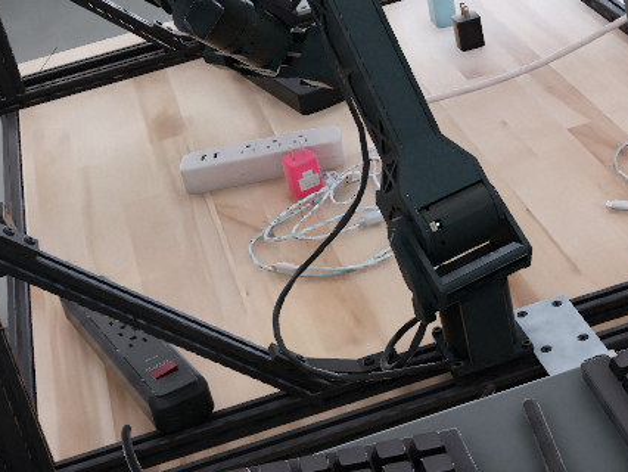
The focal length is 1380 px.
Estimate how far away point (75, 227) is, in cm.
147.6
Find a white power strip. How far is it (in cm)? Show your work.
Pixel: (322, 142)
Opposite edges: (181, 175), (343, 144)
Apparent span = √((343 - 181)² + (175 - 144)²) = 165 px
Real span ≈ 17.6 cm
Depth = focal length × real span / apparent span = 1380 × 17.6 / 165 = 147.2 cm
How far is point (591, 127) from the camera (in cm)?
142.5
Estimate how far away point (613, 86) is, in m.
1.500
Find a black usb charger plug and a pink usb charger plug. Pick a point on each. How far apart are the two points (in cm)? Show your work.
Black usb charger plug: at (469, 33), depth ≈ 166.1 cm
Pink usb charger plug: at (307, 170), depth ≈ 141.1 cm
Difference across the image ≈ 25.8 cm
Depth difference = 166.1 - 141.1 = 25.0 cm
Straight-line distance = √(difference across the image² + depth difference²) = √(25.8² + 25.0²) = 35.9 cm
